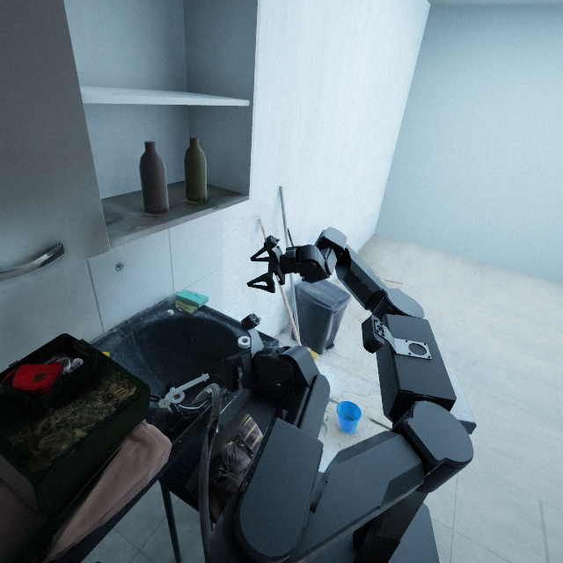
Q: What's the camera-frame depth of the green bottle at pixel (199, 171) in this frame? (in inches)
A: From the lens, the green bottle at pixel (199, 171) is about 38.6 inches away.
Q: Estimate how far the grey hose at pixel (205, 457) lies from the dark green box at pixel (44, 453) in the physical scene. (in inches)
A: The dark green box at pixel (44, 453) and the grey hose at pixel (205, 457) are 16.7 inches apart.
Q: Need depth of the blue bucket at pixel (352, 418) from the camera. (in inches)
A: The camera sees the blue bucket at pixel (352, 418) at a depth of 82.8 inches.
